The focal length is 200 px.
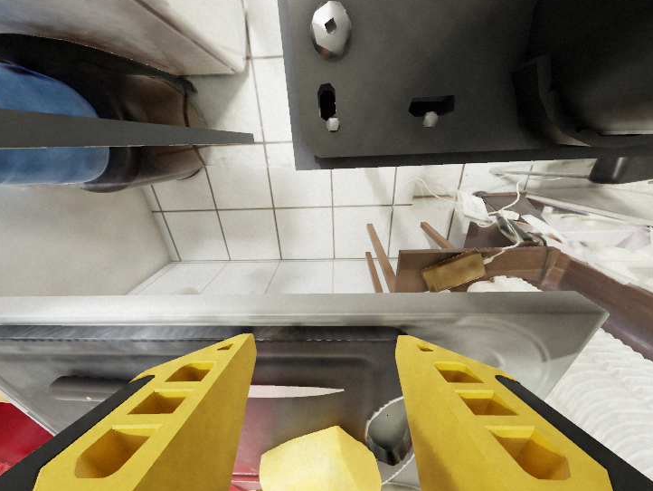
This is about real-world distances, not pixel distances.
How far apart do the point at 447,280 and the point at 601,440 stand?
29.5 centimetres

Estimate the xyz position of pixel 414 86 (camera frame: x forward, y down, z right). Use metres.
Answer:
(0.063, -0.051, 0.029)

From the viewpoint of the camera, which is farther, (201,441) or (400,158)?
(400,158)

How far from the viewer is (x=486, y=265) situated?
49.5cm

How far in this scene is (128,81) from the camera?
0.662 m

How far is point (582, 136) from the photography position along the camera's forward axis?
0.060 meters

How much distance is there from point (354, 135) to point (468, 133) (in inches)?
1.55

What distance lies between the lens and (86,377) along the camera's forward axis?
6.18 inches

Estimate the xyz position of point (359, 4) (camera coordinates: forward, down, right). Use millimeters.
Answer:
(55, -69, 10)

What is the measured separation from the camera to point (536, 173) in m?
0.765

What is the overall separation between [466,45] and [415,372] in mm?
106

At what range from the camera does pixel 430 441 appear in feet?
0.202

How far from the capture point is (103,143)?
13.48 inches

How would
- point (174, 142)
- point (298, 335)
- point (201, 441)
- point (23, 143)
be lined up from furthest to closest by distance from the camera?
point (174, 142) > point (23, 143) > point (298, 335) > point (201, 441)

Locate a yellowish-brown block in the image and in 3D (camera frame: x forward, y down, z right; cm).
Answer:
(433, 279), at (50.2, 8.2, 26.9)

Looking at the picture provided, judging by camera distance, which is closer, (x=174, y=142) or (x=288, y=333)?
(x=288, y=333)

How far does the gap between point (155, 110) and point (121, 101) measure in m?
0.113

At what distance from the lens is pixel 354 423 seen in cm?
17.2
